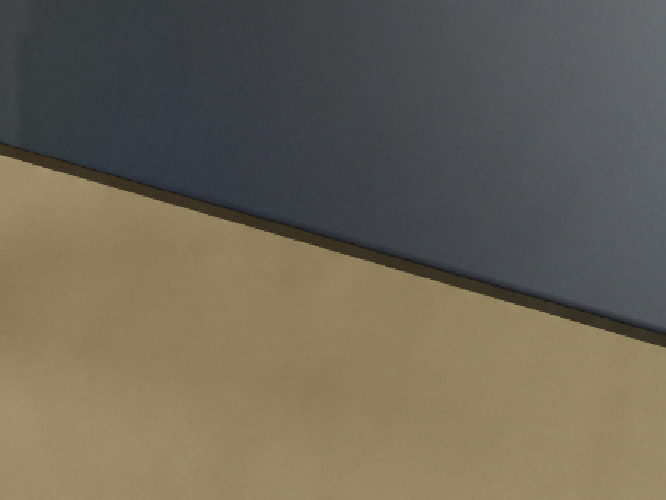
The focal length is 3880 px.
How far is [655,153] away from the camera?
1811 millimetres

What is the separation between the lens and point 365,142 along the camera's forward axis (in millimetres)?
1870

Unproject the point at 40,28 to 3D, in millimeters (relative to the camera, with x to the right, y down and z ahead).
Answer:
(-148, -112, 1969)

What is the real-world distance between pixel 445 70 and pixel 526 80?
43mm

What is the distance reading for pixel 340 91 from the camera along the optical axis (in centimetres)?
188.8

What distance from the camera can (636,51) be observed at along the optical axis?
1.839 metres

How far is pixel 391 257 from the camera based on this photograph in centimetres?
184.0

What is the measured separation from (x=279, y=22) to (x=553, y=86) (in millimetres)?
154

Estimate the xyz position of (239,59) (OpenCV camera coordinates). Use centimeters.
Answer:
(-4.6, -9.4, 191.7)

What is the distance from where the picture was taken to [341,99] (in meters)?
1.886

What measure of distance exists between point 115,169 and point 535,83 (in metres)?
0.217

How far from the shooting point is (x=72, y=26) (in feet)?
6.437

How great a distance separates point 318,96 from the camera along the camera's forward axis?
189.1cm

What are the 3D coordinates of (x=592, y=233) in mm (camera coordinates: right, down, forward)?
(121, -7, 1804)

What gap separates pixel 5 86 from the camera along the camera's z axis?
1.960 meters
